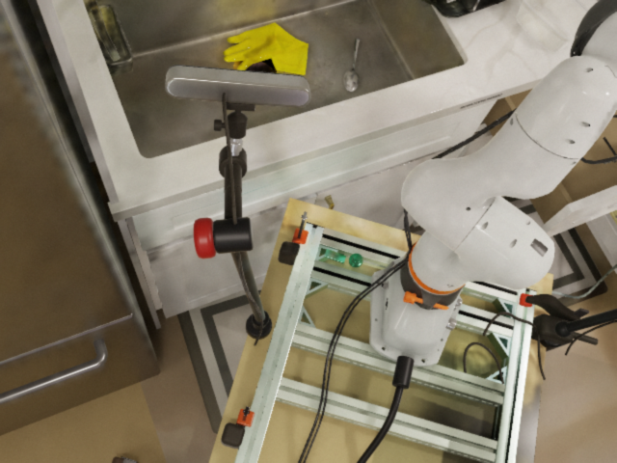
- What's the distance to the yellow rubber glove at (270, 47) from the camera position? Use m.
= 1.63
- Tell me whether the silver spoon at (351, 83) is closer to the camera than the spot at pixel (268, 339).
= No.
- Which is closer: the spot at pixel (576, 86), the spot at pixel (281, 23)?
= spot at pixel (576, 86)
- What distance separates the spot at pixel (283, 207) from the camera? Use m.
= 1.50
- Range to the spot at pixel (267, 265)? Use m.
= 1.87
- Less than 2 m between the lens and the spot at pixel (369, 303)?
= Yes.
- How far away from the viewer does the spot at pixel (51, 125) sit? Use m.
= 0.67
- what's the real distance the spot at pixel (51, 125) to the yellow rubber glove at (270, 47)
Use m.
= 1.03
